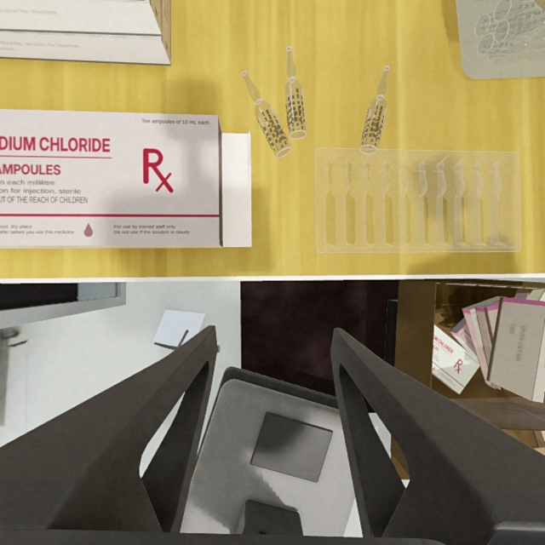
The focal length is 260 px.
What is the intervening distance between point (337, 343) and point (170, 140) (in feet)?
0.682

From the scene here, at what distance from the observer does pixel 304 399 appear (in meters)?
0.796

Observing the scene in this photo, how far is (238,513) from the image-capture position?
72.3 cm

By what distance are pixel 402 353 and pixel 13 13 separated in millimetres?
868

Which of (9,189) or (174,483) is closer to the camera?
(174,483)

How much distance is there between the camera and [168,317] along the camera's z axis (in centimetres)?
89.6

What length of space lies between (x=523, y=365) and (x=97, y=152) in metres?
0.843

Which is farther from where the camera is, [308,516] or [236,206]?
[308,516]

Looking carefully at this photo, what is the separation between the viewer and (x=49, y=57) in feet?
0.765

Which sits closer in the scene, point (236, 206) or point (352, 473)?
point (352, 473)

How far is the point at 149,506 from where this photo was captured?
0.059 metres

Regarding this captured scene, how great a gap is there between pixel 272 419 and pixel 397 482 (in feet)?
2.402

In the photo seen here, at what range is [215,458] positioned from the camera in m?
0.721

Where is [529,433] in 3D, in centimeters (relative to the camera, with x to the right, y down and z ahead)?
(76.6, 47.9, 78.4)

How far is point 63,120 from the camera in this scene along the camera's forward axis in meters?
0.211

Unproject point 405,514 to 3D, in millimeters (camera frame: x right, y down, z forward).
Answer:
(28, 51, 55)

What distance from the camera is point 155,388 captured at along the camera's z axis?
2.41 inches
